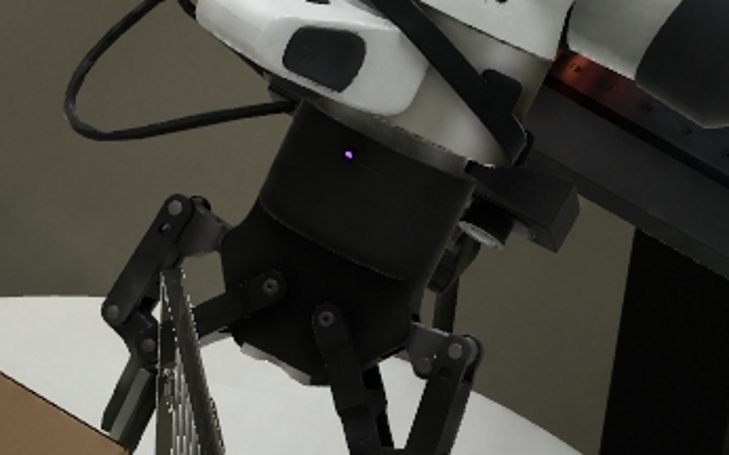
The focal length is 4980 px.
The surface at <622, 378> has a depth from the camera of 2.97 metres.
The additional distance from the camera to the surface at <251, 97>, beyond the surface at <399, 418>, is 1.05 metres.
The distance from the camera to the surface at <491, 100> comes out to 1.88 metres.
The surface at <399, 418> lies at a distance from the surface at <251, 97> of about 1.07 metres.
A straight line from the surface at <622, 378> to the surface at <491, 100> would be 1.10 metres long.
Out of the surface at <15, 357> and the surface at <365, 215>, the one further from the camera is the surface at <15, 357>.
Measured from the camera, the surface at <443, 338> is 1.91 metres away.
